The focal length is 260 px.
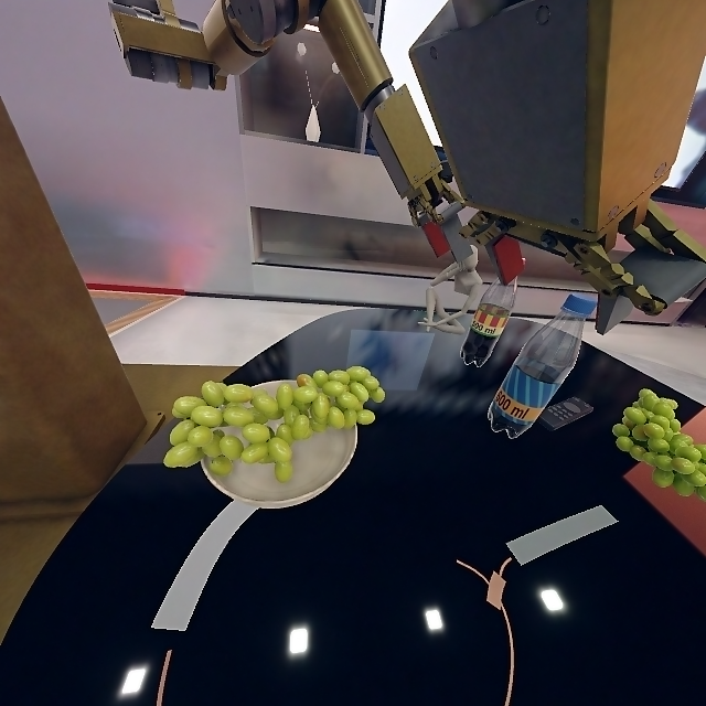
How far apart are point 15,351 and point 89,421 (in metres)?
0.128

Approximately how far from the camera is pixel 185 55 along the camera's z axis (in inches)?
15.94

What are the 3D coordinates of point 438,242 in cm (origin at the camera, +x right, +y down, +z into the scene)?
(13.9, -18.1, 42.2)

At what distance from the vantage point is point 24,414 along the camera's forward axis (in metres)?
0.267

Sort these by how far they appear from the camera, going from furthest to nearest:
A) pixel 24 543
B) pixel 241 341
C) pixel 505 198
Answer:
pixel 241 341 > pixel 24 543 > pixel 505 198

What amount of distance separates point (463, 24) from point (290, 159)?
1.513 meters

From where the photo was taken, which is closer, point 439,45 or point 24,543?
point 439,45

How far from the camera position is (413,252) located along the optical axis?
74.97 inches

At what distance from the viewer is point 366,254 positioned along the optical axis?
187.4 cm

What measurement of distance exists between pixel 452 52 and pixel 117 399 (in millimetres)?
517

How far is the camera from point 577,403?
504mm

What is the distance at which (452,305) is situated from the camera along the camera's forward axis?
1.864m

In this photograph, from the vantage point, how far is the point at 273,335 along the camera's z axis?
52.54 inches

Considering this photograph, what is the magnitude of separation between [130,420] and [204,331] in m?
0.982

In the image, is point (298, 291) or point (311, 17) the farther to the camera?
point (298, 291)

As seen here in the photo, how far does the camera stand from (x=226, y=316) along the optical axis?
145.4 cm

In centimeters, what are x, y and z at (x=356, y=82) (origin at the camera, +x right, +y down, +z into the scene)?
(0.4, -31.3, 29.9)
